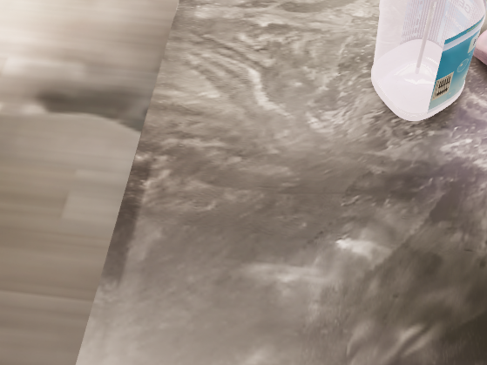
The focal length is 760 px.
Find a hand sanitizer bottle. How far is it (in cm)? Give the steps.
Position in the image: (436, 23)
Edges: (377, 31), (474, 47)
Span in pixels = √((474 - 377)² + (47 - 31)²) = 98 px
Actual span ≈ 11.9 cm
Depth = focal length × actual span / span in pixels = 760 × 11.9 / 98 = 92.3 cm
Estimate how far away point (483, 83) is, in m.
1.045
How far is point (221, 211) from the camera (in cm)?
93.7
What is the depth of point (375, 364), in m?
0.844
